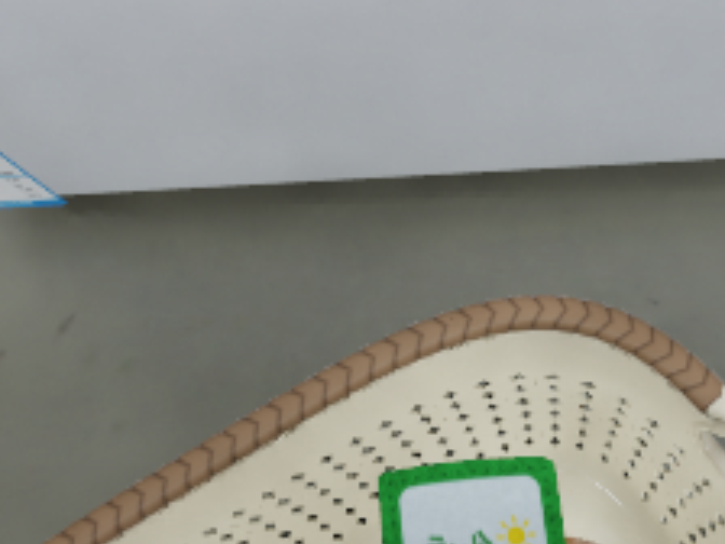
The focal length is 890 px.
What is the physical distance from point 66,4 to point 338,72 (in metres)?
0.10

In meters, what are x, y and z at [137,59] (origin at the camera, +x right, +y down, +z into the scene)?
(-0.085, -0.081, 0.346)

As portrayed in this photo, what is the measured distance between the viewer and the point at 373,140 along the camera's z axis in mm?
399

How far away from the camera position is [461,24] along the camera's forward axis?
313 mm

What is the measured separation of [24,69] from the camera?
0.36m

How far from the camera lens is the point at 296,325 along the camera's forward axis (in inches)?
18.22

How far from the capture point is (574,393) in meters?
0.33

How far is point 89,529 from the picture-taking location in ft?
0.93

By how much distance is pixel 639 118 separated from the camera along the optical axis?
1.207 feet

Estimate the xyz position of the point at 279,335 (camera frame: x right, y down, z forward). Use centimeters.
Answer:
(-4.1, 3.2, 46.3)

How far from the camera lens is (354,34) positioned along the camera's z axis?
0.32m

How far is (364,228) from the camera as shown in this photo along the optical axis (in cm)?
47.4

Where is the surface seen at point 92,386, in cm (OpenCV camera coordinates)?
(-13.8, 5.9, 47.6)
